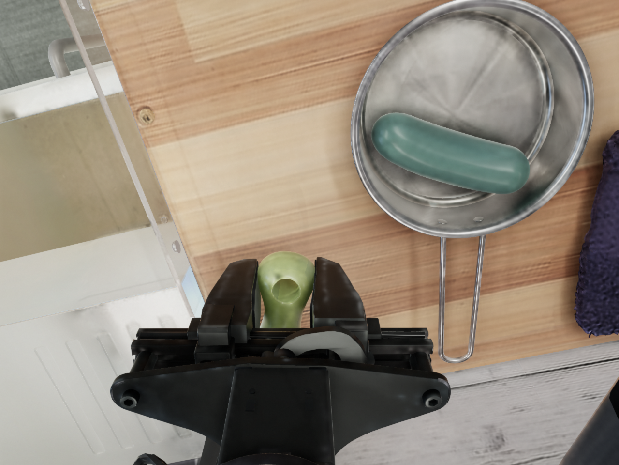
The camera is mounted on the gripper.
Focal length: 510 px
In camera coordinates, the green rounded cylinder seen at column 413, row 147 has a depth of 0.214 m.
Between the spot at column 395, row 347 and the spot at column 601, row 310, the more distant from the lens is the spot at column 601, row 310.
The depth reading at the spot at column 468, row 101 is 0.232 m.
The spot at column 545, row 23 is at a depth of 0.193 m.
